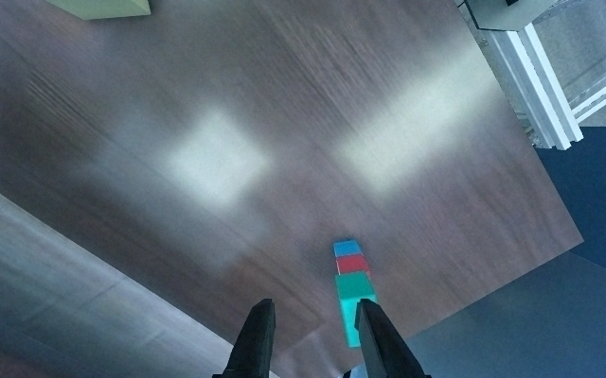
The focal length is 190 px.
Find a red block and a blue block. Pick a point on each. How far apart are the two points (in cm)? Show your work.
Red block: pixel (351, 266), depth ~ 18.8 cm
Blue block: pixel (346, 246), depth ~ 22.3 cm
Gap in the image plane ~ 1.0 cm
Depth gap = 22.3 - 18.8 = 3.5 cm
Total distance = sqrt(gap in the image plane**2 + depth gap**2) = sqrt(1.0**2 + 3.5**2) = 3.6 cm
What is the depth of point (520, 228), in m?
0.23
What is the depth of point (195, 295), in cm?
26.2
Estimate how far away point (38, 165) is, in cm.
20.6
